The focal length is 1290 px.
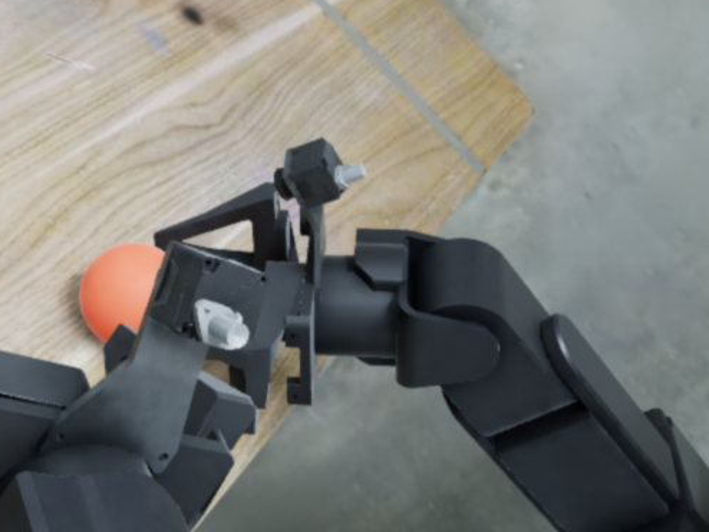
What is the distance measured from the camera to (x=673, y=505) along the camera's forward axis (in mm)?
797

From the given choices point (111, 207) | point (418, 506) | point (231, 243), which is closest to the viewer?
point (111, 207)

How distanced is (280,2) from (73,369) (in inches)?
30.50

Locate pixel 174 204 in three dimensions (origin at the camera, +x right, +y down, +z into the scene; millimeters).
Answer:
(-121, -42, 866)

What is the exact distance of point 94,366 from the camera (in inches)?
28.55

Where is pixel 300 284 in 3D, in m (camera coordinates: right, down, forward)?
(-0.029, 0.010, 0.691)

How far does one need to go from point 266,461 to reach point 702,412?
22.50 inches

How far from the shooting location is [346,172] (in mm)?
664

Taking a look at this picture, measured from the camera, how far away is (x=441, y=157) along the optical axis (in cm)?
118.1

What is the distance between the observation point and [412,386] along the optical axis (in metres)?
0.714

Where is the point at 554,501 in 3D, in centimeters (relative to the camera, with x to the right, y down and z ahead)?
(12.0, 14.1, 78.4)

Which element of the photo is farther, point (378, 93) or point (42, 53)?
point (378, 93)

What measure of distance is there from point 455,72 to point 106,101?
0.519 meters

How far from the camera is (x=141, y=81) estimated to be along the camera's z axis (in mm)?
927

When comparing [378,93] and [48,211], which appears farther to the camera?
[378,93]

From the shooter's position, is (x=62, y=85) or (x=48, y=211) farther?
(x=62, y=85)

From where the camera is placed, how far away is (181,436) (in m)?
0.433

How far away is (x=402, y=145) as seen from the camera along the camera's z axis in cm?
114.3

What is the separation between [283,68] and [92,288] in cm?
42.0

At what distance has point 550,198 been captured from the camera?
1446mm

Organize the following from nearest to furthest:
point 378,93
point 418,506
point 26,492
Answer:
1. point 26,492
2. point 378,93
3. point 418,506

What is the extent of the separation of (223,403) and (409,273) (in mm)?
294

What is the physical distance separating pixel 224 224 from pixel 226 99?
25.3 cm
